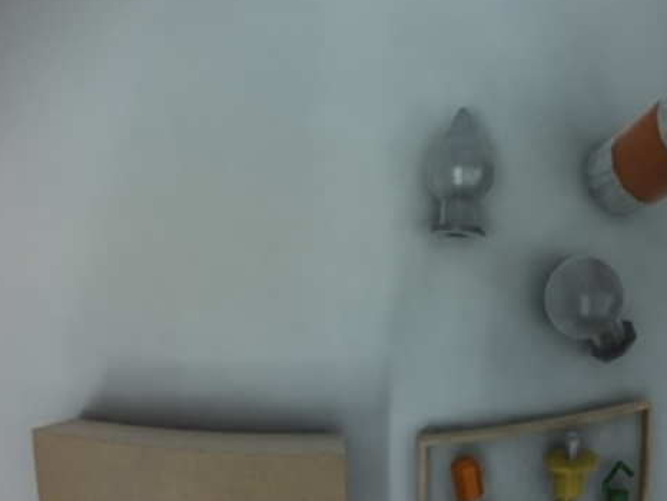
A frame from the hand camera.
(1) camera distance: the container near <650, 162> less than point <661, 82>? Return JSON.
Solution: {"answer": true}
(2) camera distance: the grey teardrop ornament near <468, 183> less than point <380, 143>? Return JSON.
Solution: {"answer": true}
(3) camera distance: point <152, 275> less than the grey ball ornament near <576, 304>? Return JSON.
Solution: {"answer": false}
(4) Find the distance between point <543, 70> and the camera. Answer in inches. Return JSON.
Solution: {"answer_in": 9.5}
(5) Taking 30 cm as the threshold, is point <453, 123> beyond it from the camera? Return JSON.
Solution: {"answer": false}
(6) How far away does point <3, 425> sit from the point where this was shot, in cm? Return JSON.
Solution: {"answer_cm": 19.9}
